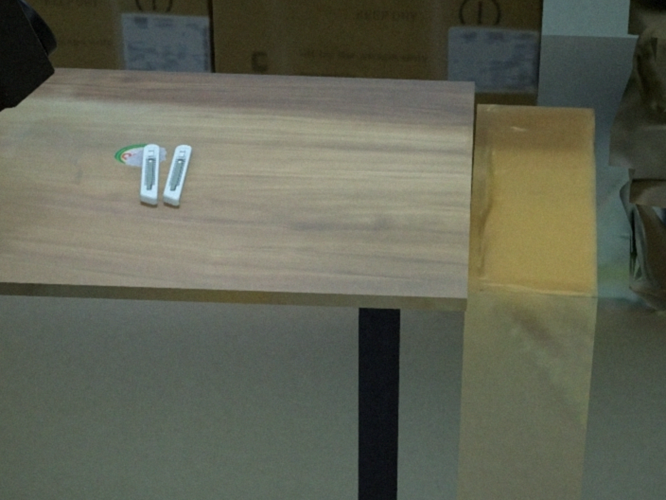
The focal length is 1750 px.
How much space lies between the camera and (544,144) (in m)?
2.421

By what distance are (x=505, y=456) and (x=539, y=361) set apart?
15.0 centimetres

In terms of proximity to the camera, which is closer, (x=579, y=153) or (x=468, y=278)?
(x=468, y=278)

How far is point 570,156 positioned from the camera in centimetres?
238.8

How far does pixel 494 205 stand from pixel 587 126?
0.278 m

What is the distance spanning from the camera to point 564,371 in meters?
2.122

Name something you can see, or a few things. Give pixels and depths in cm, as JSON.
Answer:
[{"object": "white utility knife", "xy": [150, 189], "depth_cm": 224.0}]

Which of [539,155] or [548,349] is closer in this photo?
[548,349]

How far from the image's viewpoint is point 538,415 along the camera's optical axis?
215.8 cm

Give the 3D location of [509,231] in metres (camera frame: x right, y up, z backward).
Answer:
(0.223, 0.023, -2.209)

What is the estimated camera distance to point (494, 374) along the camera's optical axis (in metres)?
2.134

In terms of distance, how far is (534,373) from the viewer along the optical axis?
212.8cm

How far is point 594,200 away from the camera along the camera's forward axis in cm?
227.9

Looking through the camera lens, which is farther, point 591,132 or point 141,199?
point 591,132

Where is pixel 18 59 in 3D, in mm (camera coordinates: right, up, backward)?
(-345, 209, -1919)

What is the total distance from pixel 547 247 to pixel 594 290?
11.2 centimetres

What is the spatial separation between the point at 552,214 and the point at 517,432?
28.7cm

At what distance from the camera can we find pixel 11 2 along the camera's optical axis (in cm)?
186.0
